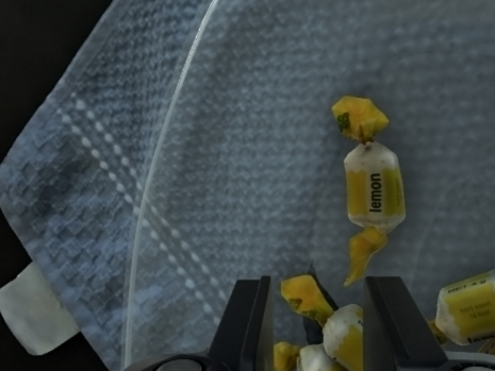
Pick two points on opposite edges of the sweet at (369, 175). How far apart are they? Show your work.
Physical size ~ 4.2 cm
Edges: (364, 99), (374, 251)
Apparent size = sqrt((374 - 364)**2 + (251 - 99)**2) = 152 px
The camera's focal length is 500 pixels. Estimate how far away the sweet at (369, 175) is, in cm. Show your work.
Distance from the camera = focal length * physical size / apparent size = 500 * 4.2 / 152 = 13.8 cm
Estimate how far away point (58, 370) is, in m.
0.216
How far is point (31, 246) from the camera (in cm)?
20.3
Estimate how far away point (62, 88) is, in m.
0.185
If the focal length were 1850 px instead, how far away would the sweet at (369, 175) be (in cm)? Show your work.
Distance from the camera = focal length * physical size / apparent size = 1850 * 4.2 / 152 = 51.1 cm
